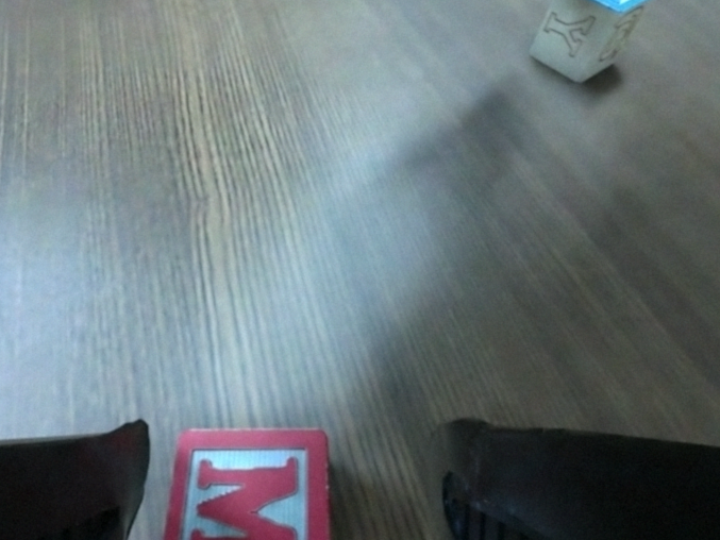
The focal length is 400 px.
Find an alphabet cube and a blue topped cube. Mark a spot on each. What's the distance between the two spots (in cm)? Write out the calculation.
Alphabet cube: pixel (224, 538), depth ≈ 7.2 cm
Blue topped cube: pixel (576, 37), depth ≈ 17.8 cm
Difference across the image ≈ 20.7 cm
Depth difference = 17.8 − 7.2 = 10.6 cm
Straight-line distance = √(difference across the image² + depth difference²) = √(20.7² + 10.6²) = 23.3 cm
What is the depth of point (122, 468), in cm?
6.8
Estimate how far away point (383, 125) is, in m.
0.173
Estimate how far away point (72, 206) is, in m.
0.149
